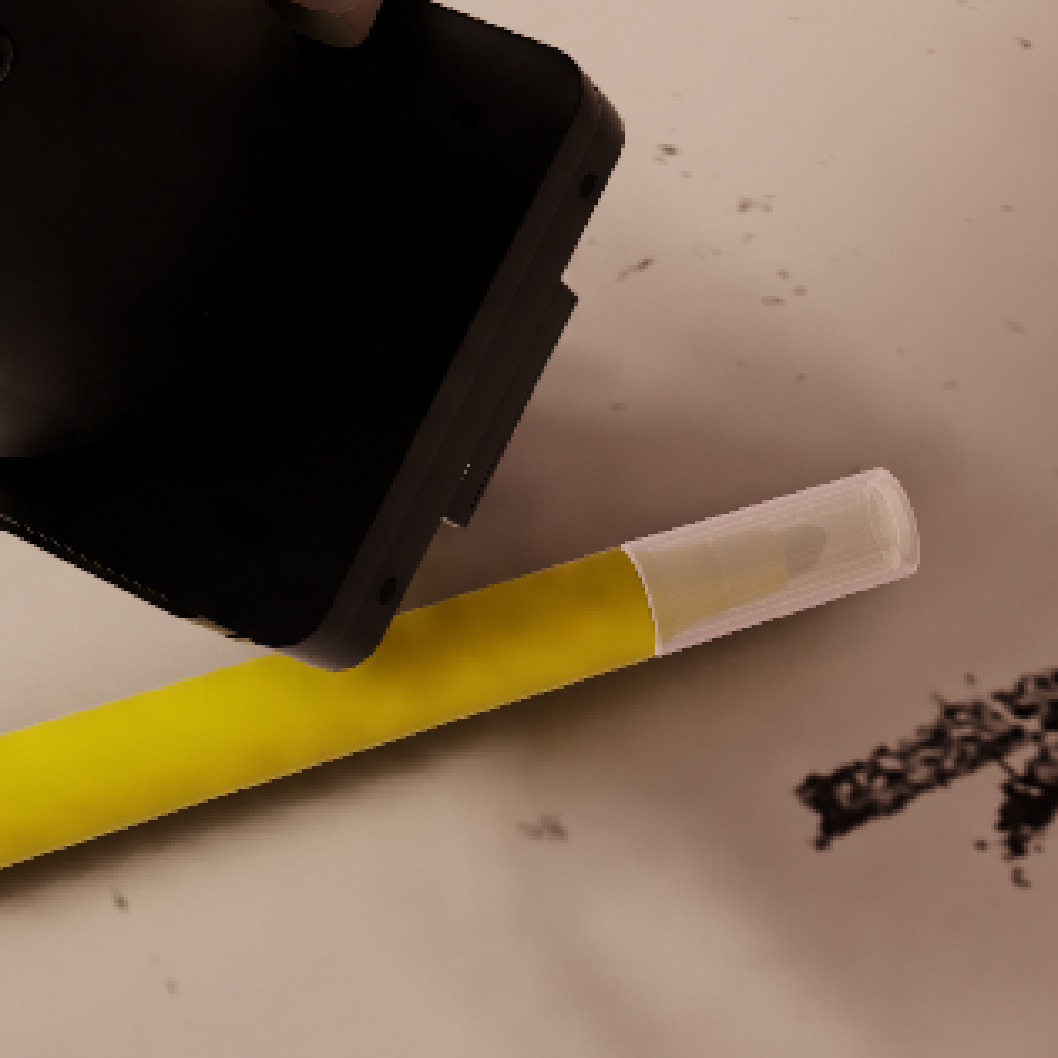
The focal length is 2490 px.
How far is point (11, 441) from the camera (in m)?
0.241
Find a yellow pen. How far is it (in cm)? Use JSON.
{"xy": [209, 727], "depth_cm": 30.0}
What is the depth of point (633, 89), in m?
0.405
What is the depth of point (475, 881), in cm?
30.1
